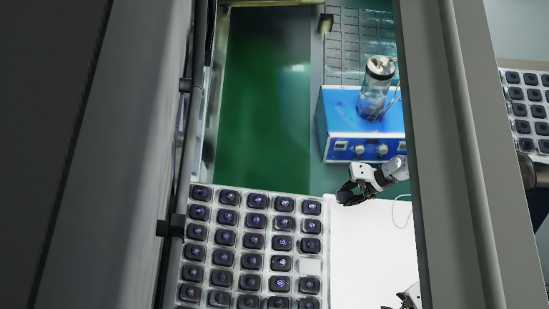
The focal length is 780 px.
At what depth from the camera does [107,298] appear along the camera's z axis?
1001mm

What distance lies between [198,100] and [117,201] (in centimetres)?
97.1

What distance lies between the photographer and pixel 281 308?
1.769 m

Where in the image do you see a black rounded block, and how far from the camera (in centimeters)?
[312,247], 187.8 centimeters

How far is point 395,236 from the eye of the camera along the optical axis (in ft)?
6.802

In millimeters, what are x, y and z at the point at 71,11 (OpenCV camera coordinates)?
(-207, -145, 795)

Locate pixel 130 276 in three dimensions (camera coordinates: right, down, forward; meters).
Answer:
(-0.232, 0.196, 1.258)

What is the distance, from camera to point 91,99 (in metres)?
0.738

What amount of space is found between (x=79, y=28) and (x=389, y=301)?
4.437 ft

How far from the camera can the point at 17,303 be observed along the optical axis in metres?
0.584

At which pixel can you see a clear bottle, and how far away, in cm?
(371, 88), 208.8 cm

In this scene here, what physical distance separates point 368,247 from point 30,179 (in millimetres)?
1472

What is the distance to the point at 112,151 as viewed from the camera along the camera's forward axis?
91.4 cm

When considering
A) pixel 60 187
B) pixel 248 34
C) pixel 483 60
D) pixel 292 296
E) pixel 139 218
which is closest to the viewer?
pixel 60 187

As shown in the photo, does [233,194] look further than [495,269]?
Yes

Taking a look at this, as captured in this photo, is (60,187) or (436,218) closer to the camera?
(60,187)

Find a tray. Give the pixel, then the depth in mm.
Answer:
[321, 272], 1850 mm

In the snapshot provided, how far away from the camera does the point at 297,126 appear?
2.289 metres

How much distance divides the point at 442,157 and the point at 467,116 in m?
0.088

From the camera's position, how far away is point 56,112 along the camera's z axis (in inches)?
27.84
